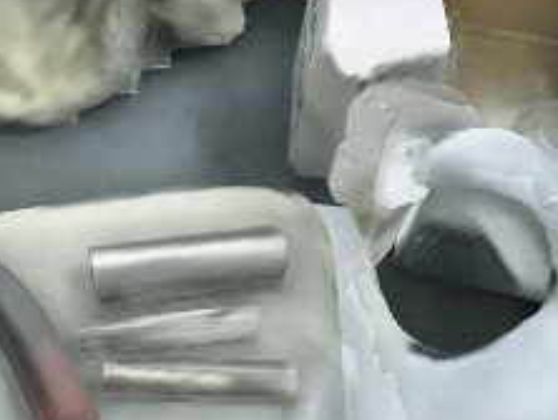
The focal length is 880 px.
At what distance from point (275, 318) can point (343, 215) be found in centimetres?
4.0

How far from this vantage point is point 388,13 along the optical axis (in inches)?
8.68

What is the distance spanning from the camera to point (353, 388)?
217 millimetres

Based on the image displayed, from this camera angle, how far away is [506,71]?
25.2 cm

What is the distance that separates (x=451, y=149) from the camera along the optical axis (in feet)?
0.62

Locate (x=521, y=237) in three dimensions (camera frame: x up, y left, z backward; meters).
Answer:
(-0.006, -0.058, -0.219)

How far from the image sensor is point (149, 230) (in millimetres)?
234

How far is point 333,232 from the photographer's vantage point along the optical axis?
24.4cm

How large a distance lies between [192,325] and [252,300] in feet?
0.07

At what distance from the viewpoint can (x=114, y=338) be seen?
20.8 centimetres

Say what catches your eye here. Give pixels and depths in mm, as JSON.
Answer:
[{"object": "socket", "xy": [260, 378], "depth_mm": 205}]

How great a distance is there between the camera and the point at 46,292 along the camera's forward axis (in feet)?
0.72

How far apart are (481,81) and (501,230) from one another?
0.186ft

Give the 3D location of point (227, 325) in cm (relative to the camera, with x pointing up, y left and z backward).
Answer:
(-2.8, 1.3, -21.4)
